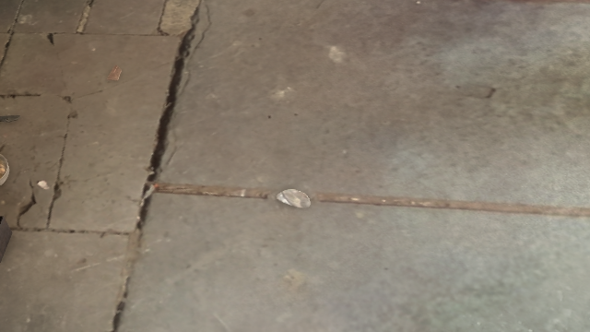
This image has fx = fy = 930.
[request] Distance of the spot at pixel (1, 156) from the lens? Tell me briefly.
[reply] The depth of the spot at pixel (1, 156) is 2.09m.
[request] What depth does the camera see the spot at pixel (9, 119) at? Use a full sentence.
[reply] Seen from the camera, the spot at pixel (9, 119) lies at a depth of 2.18m.
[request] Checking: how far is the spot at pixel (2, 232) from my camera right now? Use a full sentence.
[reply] Judging by eye, the spot at pixel (2, 232) is 1.93m from the camera.
